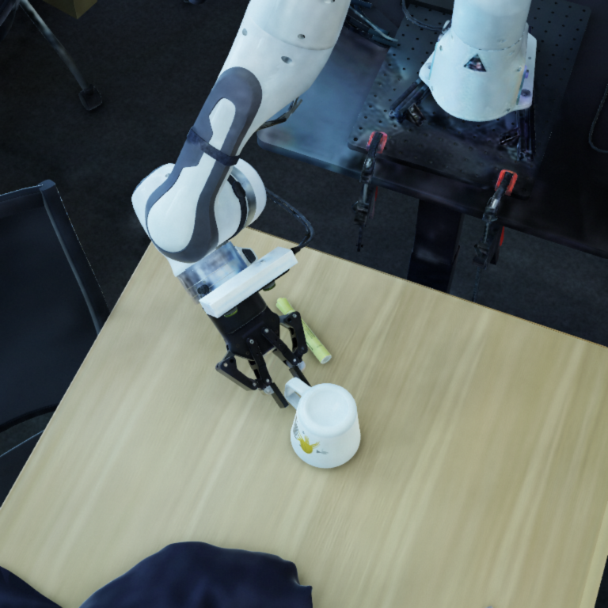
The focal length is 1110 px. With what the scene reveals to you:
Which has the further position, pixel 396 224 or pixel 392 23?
pixel 396 224

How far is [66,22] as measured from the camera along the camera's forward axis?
2.935 meters

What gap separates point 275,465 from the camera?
1.495m

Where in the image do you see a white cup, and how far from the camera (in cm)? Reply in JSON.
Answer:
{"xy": [317, 440], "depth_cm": 143.8}

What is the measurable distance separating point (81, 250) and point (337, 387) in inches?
16.12

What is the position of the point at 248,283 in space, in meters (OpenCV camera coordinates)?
(-0.070, -0.026, 1.404)

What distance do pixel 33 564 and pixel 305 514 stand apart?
355 millimetres

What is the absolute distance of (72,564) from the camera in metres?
1.421

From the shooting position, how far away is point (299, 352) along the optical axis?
1.508 metres

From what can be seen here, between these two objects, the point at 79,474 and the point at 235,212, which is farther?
the point at 79,474

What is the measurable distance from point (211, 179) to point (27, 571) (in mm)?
559

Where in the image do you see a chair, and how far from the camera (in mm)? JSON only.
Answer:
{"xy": [94, 97], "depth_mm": 2741}

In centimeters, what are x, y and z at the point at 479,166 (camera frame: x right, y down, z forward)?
(27.9, -21.8, 175.9)

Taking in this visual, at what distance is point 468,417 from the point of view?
1.536 meters

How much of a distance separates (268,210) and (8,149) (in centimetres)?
66.5

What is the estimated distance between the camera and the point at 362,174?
171.2cm

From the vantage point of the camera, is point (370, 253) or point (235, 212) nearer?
point (235, 212)

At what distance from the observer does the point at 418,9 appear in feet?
6.389

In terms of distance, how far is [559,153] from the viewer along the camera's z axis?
1792 mm
